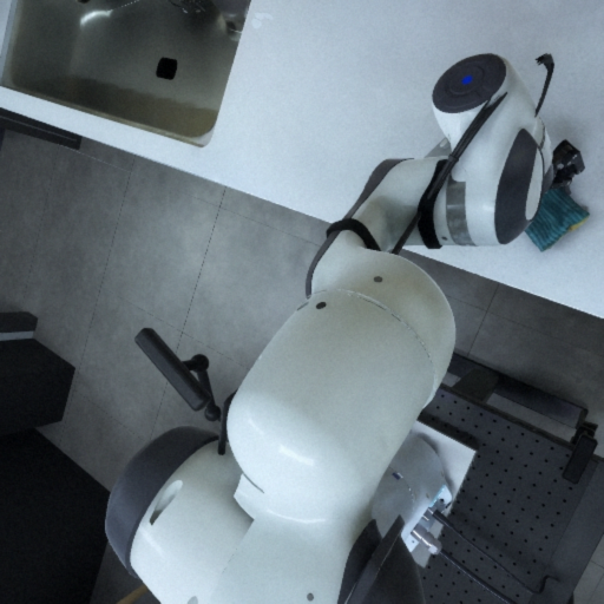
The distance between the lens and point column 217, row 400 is 208.9 centimetres.
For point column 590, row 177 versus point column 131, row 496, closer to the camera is point column 131, row 496.
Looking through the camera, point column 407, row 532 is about 80.3 centimetres away.
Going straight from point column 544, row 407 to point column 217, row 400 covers 129.3 centimetres.
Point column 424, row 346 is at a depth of 29.1 centimetres.
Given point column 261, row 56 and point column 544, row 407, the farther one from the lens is point column 544, row 407.
